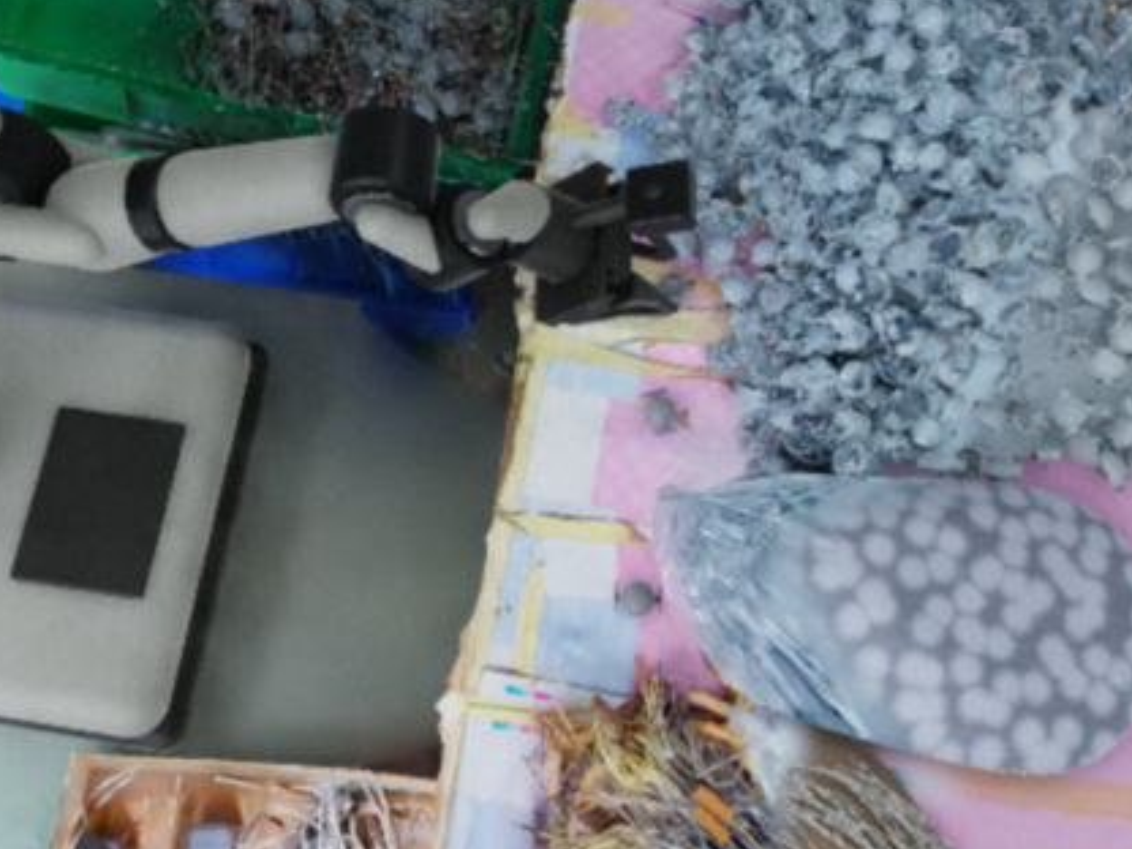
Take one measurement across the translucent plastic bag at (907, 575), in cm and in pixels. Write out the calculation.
Actual size: about 17.4 cm
Edge pixels: (894, 748), (915, 479)
Size in pixels = sqrt((915 - 894)^2 + (748 - 479)^2) = 270 px
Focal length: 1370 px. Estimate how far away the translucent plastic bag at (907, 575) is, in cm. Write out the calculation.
Distance = focal length * actual size / size in pixels = 1370 * 17.4 / 270 = 88.3 cm
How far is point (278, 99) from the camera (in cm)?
131.6
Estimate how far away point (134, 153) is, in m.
1.383
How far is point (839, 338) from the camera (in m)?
0.960
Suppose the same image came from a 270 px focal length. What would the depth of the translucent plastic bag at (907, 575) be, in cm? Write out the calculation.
Distance = focal length * actual size / size in pixels = 270 * 17.4 / 270 = 17.4 cm
